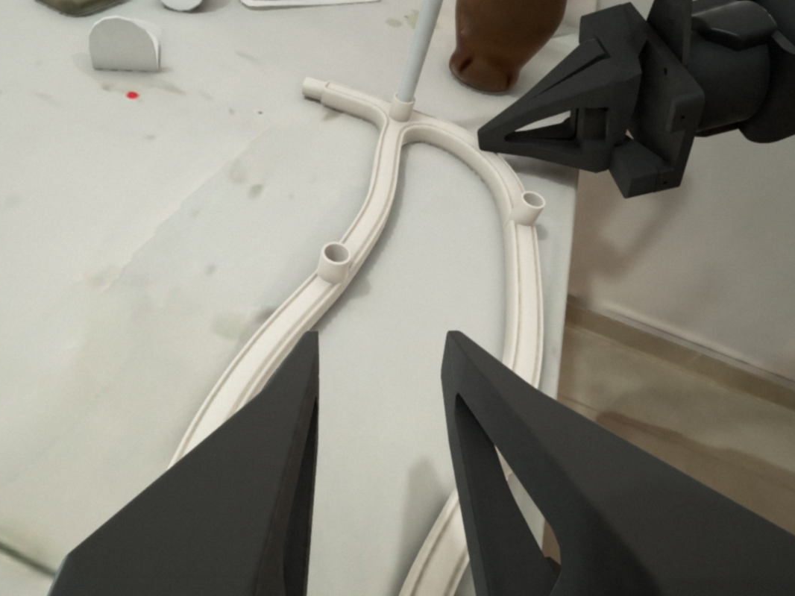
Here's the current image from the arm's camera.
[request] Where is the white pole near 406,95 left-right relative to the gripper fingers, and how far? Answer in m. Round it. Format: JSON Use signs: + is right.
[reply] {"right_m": 0.03}
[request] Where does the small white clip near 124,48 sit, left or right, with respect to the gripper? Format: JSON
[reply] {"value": "left"}
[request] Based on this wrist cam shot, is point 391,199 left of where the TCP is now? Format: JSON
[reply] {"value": false}
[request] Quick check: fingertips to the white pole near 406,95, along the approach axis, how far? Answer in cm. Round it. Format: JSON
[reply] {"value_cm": 24}
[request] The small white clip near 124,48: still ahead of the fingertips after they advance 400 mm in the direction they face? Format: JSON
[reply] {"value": false}
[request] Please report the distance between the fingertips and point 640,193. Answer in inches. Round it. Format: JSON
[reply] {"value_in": 10}
